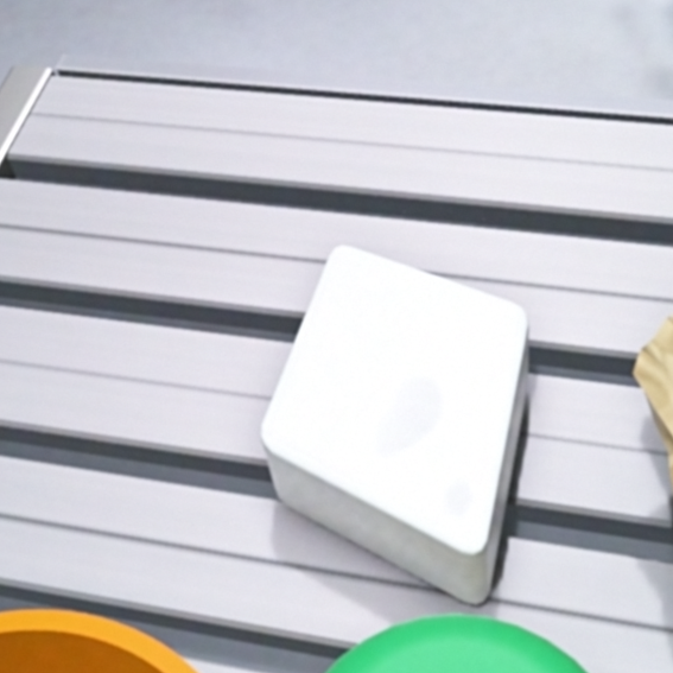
From this vantage point, how far off is the surface at x=480, y=474 in inches? Answer: 10
From this vantage point, how far off is the white block at x=400, y=374 in inches? Answer: 10
From this vantage point, how far off is the surface at x=36, y=567 in inches? Answer: 11
